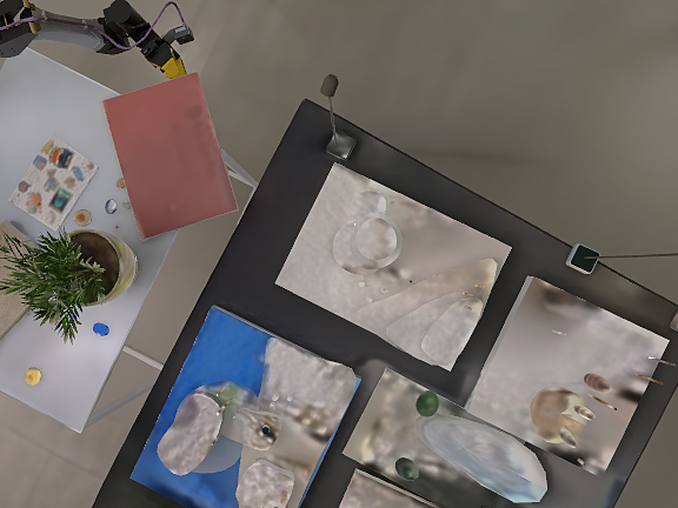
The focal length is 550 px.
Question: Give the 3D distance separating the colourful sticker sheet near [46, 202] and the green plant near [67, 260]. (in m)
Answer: 0.35 m

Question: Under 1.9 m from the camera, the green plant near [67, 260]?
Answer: yep

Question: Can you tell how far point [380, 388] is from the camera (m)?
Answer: 1.41 m

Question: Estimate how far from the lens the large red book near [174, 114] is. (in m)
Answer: 1.39 m

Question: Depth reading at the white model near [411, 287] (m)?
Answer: 1.34 m

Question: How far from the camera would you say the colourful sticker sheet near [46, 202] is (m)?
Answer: 1.40 m

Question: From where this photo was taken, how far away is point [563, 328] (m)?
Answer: 1.37 m

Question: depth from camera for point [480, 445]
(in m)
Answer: 1.36 m

